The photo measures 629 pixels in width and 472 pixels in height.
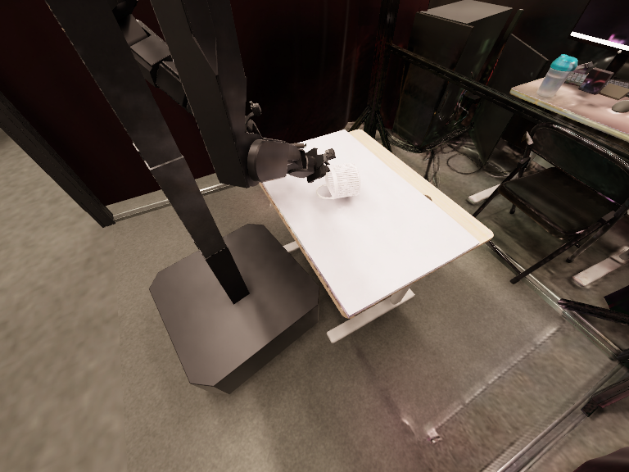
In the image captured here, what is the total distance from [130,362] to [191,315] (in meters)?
0.44

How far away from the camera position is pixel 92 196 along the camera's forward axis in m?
1.56

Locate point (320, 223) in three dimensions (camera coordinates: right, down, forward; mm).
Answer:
(21, -43, 853)

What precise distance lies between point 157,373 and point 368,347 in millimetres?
978

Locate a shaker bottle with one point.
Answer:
(562, 66)

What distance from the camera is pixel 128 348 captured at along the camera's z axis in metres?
1.21

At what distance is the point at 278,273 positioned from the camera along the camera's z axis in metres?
1.18

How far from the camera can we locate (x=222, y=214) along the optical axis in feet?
5.79

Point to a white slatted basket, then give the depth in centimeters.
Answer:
(336, 177), 81.9 centimeters

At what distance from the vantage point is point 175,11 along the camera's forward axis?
29.9 cm

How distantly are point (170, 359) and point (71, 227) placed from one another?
127.5 cm

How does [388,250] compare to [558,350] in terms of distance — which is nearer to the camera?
[388,250]

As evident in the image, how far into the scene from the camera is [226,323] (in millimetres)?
1033

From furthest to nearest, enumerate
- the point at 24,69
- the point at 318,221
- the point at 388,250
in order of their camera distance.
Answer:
the point at 24,69 > the point at 318,221 > the point at 388,250

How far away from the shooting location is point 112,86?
42.8 centimetres

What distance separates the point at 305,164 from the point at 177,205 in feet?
1.27

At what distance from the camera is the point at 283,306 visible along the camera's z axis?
1.07 metres

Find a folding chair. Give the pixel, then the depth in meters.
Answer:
[566, 188], 1.266 meters

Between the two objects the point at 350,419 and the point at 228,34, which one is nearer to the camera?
the point at 228,34

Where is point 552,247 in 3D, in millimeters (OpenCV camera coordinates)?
(1472, 68, 1555)
